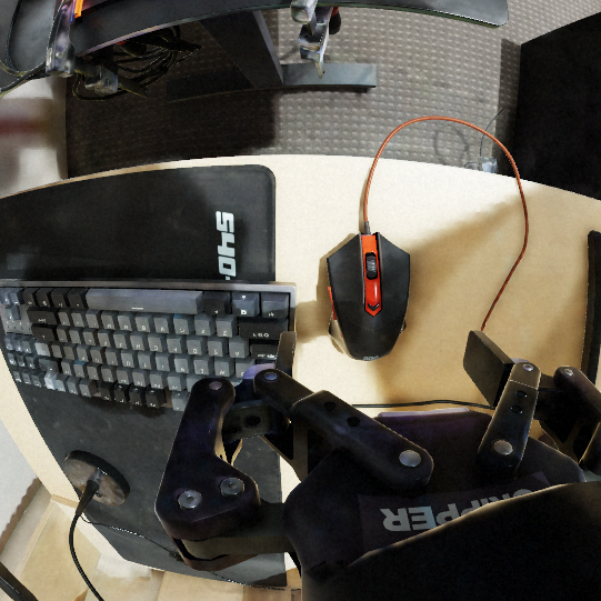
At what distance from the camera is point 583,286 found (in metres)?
0.274

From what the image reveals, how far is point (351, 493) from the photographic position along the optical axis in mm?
66

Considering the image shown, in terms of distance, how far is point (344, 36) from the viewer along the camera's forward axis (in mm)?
777

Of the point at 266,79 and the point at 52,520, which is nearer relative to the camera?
the point at 52,520

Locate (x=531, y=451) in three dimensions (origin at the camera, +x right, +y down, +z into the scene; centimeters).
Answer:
(6.4, 4.1, 7.0)

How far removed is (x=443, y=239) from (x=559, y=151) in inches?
29.21

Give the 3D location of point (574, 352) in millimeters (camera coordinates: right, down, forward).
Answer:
(334, 60, 308)

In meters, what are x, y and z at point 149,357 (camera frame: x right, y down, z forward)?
(-0.138, 0.050, 0.280)

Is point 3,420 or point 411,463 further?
point 3,420

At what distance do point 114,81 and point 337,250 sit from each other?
35.0 cm

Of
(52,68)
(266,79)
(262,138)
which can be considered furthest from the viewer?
(262,138)

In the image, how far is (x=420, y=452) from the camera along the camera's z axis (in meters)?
0.069

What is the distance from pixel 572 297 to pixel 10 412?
0.819 metres

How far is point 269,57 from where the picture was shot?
0.542 meters

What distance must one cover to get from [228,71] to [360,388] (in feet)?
2.926

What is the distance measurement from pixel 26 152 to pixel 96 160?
26.3cm

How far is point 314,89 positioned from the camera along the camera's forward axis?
85.3 cm

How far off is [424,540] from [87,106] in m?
1.327

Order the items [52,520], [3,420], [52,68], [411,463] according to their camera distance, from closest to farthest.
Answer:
[411,463]
[52,68]
[3,420]
[52,520]

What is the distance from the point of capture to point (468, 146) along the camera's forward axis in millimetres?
889

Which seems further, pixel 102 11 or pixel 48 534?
pixel 48 534

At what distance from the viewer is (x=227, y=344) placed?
0.282 metres

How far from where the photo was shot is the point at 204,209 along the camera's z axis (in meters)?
0.263
